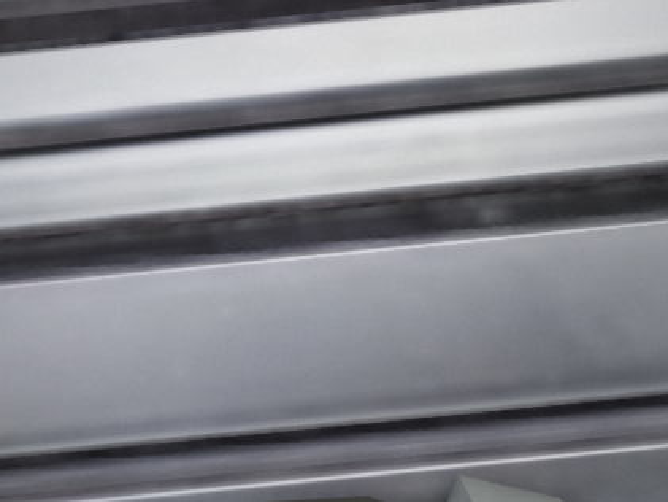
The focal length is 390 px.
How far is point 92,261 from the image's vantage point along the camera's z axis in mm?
86

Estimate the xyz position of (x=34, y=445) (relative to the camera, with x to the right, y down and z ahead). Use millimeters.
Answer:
(-53, 36, 71)

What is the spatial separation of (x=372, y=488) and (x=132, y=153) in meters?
0.072

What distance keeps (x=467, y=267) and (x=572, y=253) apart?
0.061 ft

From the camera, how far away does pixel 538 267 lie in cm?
6.6

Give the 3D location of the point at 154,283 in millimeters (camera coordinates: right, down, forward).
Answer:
(-31, 7, 72)

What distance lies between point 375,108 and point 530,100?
2.7cm

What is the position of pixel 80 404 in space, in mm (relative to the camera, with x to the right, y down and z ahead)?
(-44, 28, 71)

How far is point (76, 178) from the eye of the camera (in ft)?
0.247

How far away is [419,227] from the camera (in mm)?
80

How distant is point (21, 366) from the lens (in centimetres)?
7.3

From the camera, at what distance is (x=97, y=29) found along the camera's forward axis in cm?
9.1

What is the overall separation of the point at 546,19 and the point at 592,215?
3.7cm

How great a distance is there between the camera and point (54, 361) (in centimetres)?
7.2

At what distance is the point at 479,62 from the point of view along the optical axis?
0.232ft

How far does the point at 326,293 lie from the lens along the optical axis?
0.226 ft

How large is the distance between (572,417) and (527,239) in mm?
40

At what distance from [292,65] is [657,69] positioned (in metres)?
0.064
